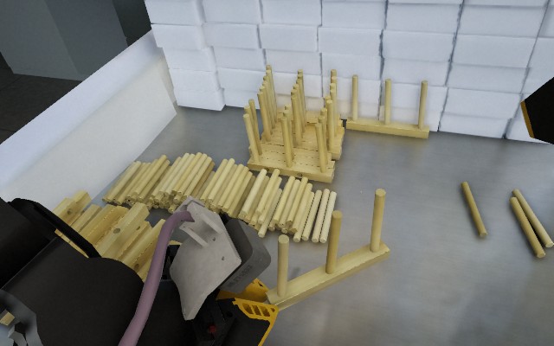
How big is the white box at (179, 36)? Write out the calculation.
Actual size: about 9.2 cm
Opposite edges: (154, 36), (205, 37)
Size in the image = sqrt((205 - 154)^2 + (37 - 36)^2) = 51 px
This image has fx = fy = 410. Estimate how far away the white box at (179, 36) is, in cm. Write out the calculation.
Depth = focal length * actual size / size in the image = 410 * 9.2 / 51 = 74.0 cm
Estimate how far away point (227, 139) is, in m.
0.704
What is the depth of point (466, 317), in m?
0.429
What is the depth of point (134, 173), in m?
0.643
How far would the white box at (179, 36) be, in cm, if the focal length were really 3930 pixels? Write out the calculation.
Depth = focal length * actual size / size in the image = 3930 * 9.2 / 51 = 708.9 cm
